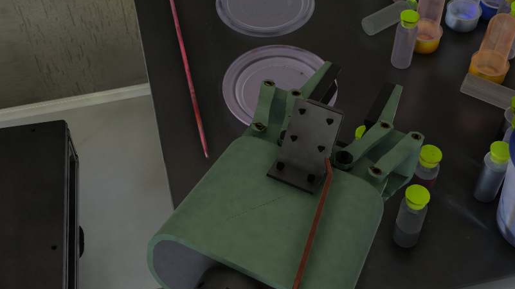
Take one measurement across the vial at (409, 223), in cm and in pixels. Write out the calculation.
Real size ≈ 1.8 cm
Edges: (396, 219), (421, 227)
Size in the image = √((421 - 396)² + (227 - 219)²) = 26 px
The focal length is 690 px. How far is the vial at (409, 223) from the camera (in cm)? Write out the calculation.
Distance from the camera = focal length · real size / size in the image = 690 · 1.8 / 26 = 47.8 cm
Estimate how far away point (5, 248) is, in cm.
112.0
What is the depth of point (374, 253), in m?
0.508
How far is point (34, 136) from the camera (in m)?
1.277
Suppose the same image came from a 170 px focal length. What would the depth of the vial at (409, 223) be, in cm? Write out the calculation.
Distance from the camera = focal length · real size / size in the image = 170 · 1.8 / 26 = 11.8 cm
